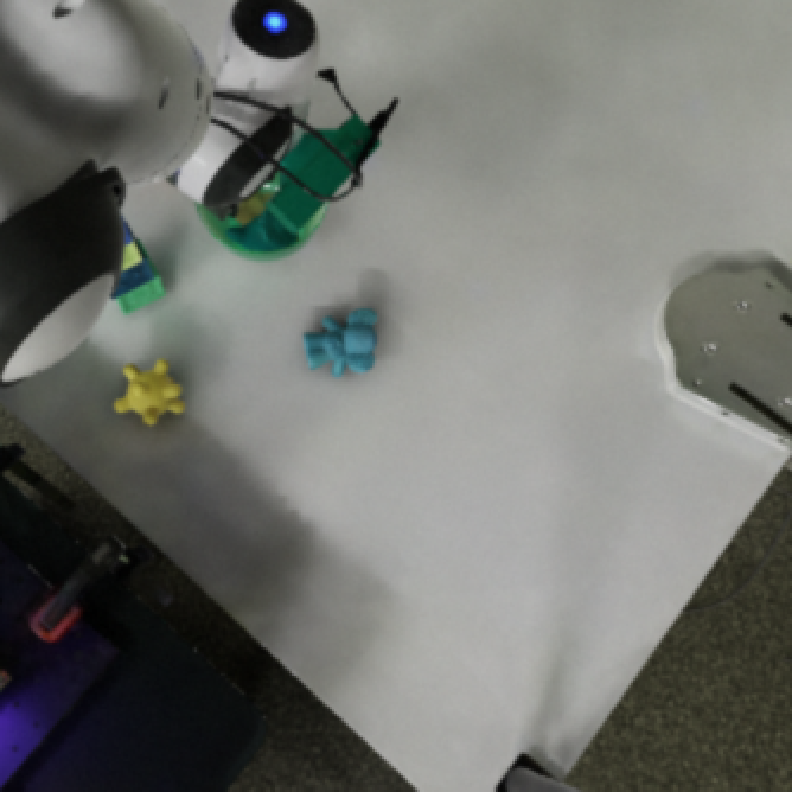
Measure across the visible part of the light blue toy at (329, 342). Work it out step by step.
True size: about 8.1 cm
Endpoints: (304, 342), (376, 342)
Size in the image = 376 - 304 = 72 px
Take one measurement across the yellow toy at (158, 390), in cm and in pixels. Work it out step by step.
True size: about 6.3 cm
Endpoints: (123, 396), (179, 387)
Size in the image = sqrt((179 - 123)^2 + (396 - 387)^2) = 57 px
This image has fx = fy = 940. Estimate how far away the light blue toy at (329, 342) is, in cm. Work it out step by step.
Depth = focal length * true size / size in the image = 940 * 8.1 / 72 = 105.8 cm
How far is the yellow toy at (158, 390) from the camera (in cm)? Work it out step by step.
Depth = focal length * true size / size in the image = 940 * 6.3 / 57 = 103.9 cm
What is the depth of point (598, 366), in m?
1.080
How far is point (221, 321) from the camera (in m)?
1.091
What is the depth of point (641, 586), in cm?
99.2
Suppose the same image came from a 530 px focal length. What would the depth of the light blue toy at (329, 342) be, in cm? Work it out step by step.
Depth = focal length * true size / size in the image = 530 * 8.1 / 72 = 59.6 cm
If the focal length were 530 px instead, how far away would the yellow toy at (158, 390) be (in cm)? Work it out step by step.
Depth = focal length * true size / size in the image = 530 * 6.3 / 57 = 58.6 cm
